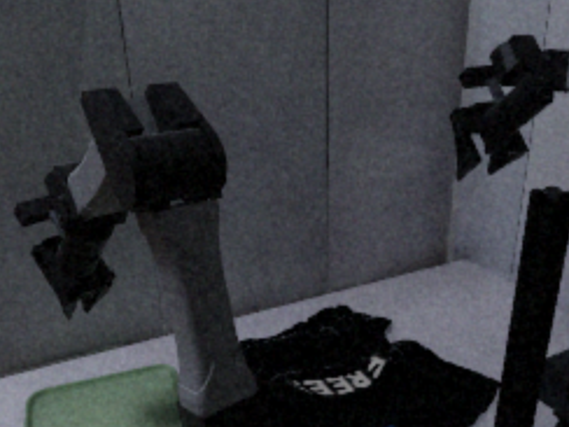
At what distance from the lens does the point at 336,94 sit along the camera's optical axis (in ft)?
4.171

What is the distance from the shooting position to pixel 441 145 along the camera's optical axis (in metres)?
1.483

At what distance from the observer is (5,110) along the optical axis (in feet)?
3.324

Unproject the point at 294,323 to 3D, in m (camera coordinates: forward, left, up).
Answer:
(1.264, -0.025, -0.248)

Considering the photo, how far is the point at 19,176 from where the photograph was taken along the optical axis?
1.049 m

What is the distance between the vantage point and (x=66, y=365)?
113.7 centimetres

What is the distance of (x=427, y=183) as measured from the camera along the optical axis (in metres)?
1.493

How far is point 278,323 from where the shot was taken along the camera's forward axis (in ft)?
4.155

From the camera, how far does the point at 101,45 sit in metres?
1.051

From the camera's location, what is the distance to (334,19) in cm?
122.0

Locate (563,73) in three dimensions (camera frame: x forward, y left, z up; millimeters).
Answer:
(828, -397, 194)

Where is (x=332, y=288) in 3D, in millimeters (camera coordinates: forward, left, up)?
(1414, -120, -191)
